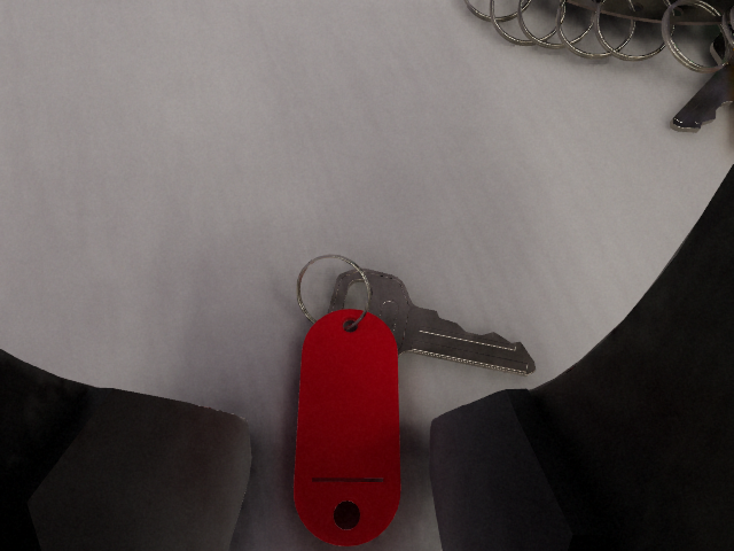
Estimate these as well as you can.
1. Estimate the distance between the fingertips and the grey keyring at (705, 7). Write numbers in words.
Sixteen centimetres
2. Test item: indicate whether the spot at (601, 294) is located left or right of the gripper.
Right
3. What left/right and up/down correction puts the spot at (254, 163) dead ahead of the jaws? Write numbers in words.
Left three centimetres, up four centimetres
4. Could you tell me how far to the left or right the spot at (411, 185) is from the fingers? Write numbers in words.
Right two centimetres
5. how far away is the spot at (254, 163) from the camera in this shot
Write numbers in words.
Fifteen centimetres
